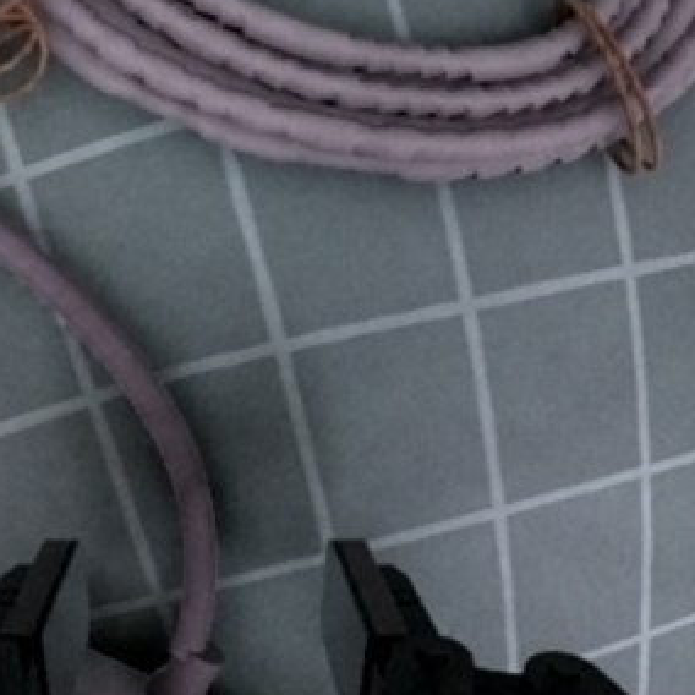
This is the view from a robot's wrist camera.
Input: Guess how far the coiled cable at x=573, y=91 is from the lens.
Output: I'd estimate 13.9 centimetres.
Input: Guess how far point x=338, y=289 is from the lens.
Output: I'd estimate 14.9 centimetres.
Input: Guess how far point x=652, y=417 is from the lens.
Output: I'd estimate 16.7 centimetres.
